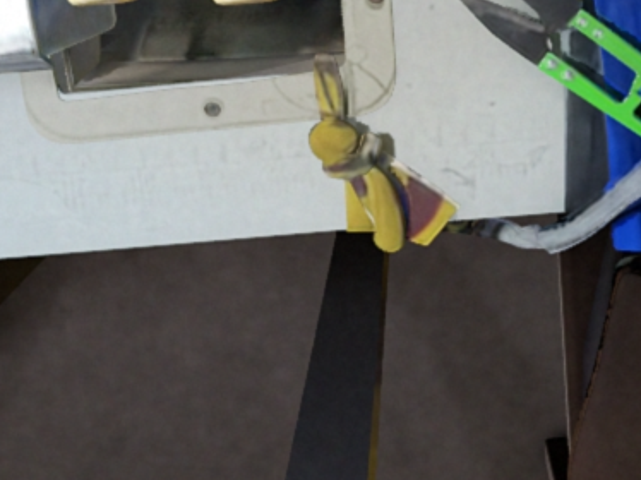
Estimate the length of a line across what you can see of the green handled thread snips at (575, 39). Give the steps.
True size ≈ 2.5 cm
Opposite edges: (551, 77), (592, 15)
Size in pixels = √((592 - 551)² + (77 - 15)²) = 74 px
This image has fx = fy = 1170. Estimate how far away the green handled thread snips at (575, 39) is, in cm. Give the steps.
Distance from the camera = focal length × true size / size in pixels = 1170 × 2.5 / 74 = 39.5 cm
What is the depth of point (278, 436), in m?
1.26
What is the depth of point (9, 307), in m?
1.22
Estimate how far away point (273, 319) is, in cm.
122.6
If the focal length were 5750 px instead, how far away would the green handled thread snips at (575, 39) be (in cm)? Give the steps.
Distance from the camera = focal length × true size / size in pixels = 5750 × 2.5 / 74 = 194.3 cm
